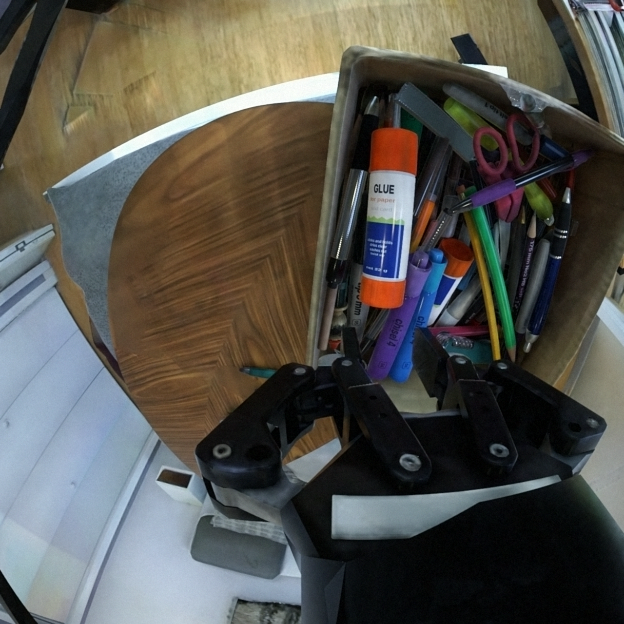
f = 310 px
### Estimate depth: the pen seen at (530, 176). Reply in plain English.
The photo places the pen seen at (530, 176) at a depth of 15.0 centimetres.

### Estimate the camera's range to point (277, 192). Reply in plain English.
The range from the camera to point (277, 192) is 25.0 centimetres.

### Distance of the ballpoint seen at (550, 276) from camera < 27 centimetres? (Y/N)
Y

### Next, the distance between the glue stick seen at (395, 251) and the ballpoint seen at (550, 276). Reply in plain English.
The straight-line distance between the glue stick seen at (395, 251) and the ballpoint seen at (550, 276) is 13.3 centimetres.

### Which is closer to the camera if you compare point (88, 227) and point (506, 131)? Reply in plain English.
Between point (88, 227) and point (506, 131), the lens is nearest to point (506, 131).

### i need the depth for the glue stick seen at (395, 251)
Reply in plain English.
The distance between the lens and the glue stick seen at (395, 251) is 16.3 centimetres.

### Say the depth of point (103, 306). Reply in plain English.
Point (103, 306) lies at roughly 96.9 centimetres from the camera.

